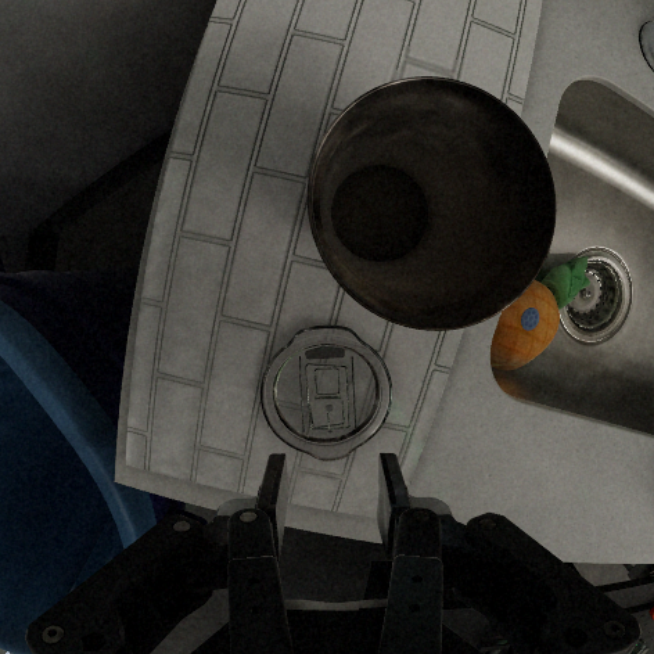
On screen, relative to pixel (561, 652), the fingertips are higher.
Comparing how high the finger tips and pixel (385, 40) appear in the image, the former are lower.
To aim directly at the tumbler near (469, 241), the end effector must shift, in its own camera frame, up.
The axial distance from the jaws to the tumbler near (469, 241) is 64 millimetres.
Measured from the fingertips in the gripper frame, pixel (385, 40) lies 35 millimetres right, 222 millimetres up and 140 millimetres forward.
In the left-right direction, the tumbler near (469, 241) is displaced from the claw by 66 millimetres right.
